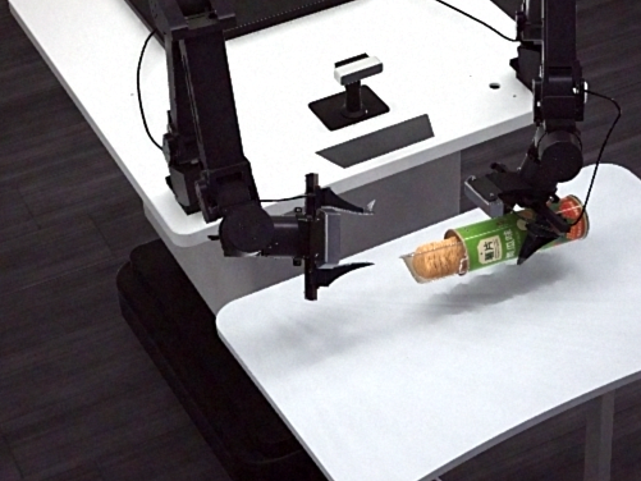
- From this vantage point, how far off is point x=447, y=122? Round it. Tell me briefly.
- Approximately 245 centimeters.
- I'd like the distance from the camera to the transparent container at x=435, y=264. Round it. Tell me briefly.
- 216 centimeters from the camera.
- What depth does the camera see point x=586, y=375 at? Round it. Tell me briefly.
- About 210 centimeters from the camera.
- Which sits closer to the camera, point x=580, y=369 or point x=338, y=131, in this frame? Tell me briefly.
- point x=580, y=369
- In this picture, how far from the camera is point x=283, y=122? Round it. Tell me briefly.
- The depth is 247 centimeters.
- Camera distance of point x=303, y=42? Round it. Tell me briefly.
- 264 centimeters, roughly.
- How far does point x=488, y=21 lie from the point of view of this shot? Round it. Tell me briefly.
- 267 centimeters or so.
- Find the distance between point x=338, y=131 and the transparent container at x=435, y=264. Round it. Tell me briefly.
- Just about 38 centimeters.
